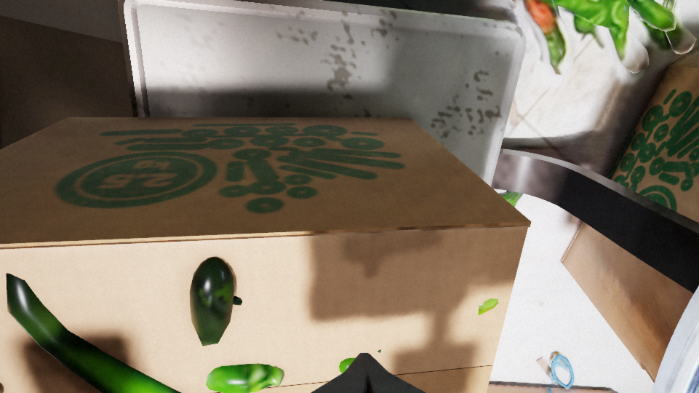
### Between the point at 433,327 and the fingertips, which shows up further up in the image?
The point at 433,327 is further up in the image.

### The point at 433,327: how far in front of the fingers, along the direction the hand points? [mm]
The point at 433,327: 40 mm.

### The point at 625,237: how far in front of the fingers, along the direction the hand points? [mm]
The point at 625,237: 202 mm.

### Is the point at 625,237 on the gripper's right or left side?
Should be right.

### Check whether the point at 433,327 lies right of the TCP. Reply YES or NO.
YES

